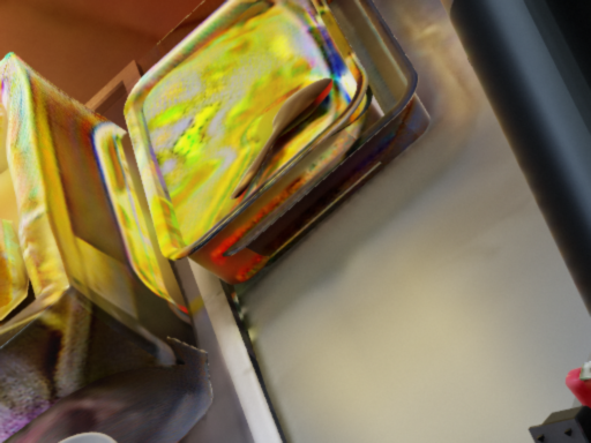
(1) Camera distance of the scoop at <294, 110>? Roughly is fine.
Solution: 1.3 meters
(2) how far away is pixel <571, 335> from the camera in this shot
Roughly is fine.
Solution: 1.1 meters
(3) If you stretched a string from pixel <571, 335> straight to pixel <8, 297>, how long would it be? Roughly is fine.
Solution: 0.5 meters
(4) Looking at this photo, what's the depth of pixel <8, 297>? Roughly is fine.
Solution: 1.4 meters
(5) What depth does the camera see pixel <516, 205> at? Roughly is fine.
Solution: 1.2 meters
